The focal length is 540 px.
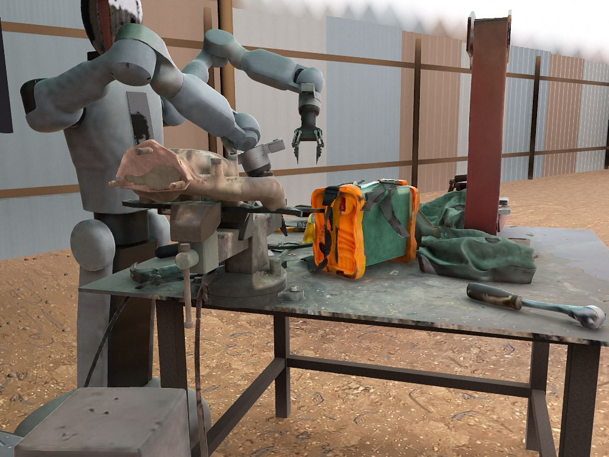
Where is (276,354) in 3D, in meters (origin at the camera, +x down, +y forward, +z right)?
(0.489, 2.102, -0.110)

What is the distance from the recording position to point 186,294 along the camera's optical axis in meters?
0.929

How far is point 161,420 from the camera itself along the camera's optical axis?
42.3 cm

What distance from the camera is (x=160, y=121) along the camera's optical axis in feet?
5.103

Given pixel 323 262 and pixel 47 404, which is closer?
pixel 323 262

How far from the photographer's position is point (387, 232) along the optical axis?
1.325m

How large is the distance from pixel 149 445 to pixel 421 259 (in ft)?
3.264

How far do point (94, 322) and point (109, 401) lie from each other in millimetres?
1208

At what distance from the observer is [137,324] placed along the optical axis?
1.661m

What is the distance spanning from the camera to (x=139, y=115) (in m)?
1.472

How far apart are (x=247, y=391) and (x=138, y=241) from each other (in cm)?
64.0

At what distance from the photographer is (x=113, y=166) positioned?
1.443 metres

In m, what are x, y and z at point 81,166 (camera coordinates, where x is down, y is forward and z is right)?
(-0.170, 1.482, -0.611)

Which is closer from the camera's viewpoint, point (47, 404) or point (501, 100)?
point (501, 100)

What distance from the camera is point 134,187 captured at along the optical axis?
0.870 m

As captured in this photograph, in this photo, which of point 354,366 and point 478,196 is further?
point 354,366

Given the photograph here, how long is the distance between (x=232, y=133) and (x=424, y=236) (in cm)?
56.3
